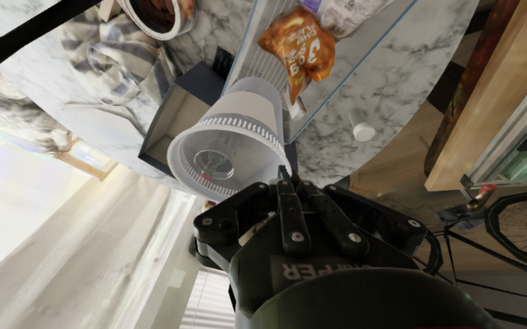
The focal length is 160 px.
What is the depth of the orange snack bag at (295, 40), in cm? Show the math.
Real span ≈ 12.7 cm
Opposite edges: (280, 13), (318, 81)
Span in the image = √((318 - 280)² + (81 - 13)²) = 78 px
Depth = focal length × real span / span in the image = 160 × 12.7 / 78 = 26.1 cm
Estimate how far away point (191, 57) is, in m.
0.343
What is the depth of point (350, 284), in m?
0.036
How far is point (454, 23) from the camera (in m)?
0.258
